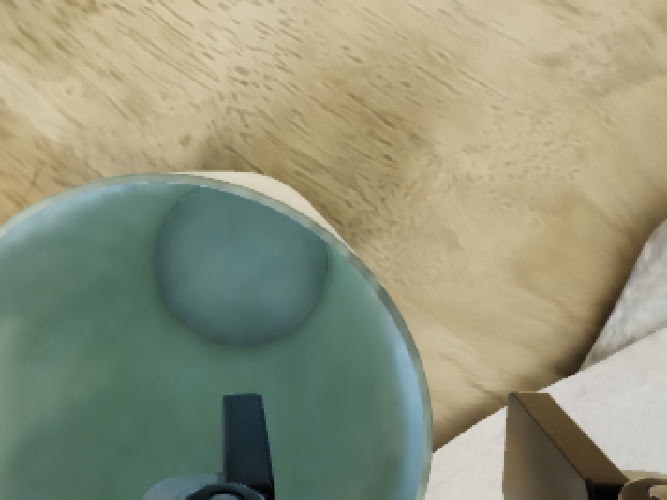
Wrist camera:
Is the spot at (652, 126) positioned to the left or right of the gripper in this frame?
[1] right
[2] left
[1]
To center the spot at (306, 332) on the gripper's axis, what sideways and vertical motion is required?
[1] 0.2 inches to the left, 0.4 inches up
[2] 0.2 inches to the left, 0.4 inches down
[2]
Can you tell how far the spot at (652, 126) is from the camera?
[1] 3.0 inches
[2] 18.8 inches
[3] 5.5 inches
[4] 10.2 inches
[4]
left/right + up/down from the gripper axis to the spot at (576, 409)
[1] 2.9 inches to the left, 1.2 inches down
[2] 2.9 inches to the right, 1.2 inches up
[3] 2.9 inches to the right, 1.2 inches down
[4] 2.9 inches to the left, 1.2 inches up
[3]
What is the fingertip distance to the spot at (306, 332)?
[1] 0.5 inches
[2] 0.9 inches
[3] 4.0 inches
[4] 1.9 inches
[3]
